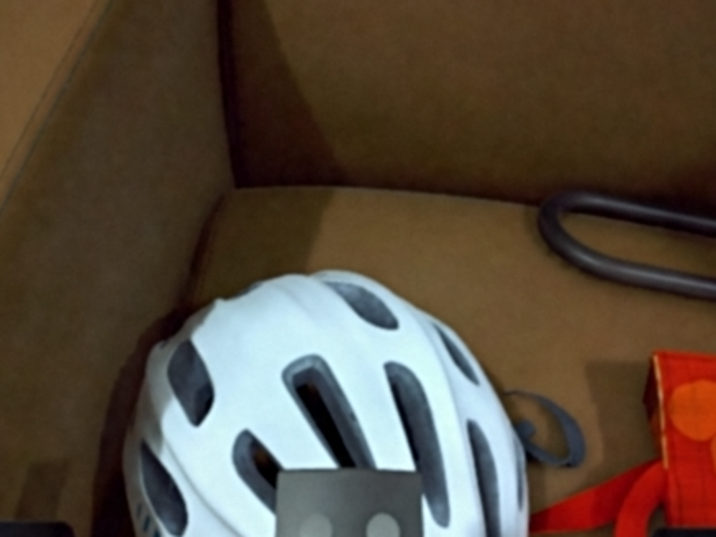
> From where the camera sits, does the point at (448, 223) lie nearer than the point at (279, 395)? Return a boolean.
False
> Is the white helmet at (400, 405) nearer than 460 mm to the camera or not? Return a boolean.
True
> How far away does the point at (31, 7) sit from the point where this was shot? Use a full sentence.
The picture puts the point at (31, 7) at a depth of 320 mm.
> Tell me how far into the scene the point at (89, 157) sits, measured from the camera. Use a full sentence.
The point at (89, 157) has a depth from the camera of 324 mm.
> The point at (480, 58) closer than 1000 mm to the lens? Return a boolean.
True
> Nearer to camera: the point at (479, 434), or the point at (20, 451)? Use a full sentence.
Of the point at (20, 451) and the point at (479, 434), the one nearer the lens is the point at (20, 451).
